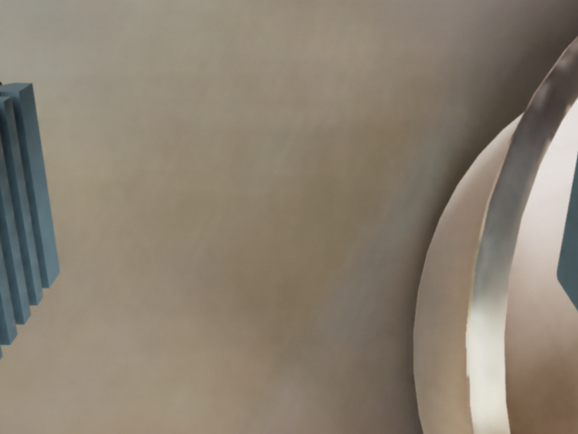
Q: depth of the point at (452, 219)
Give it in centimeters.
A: approx. 16.2 centimeters
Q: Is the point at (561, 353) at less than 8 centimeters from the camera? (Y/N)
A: N
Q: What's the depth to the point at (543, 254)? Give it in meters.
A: approx. 0.198 meters
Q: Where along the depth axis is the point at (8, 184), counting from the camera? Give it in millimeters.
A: approx. 74 millimeters
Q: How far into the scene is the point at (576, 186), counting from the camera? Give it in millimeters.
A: approx. 80 millimeters
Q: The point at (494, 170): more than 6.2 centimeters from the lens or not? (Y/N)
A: Y
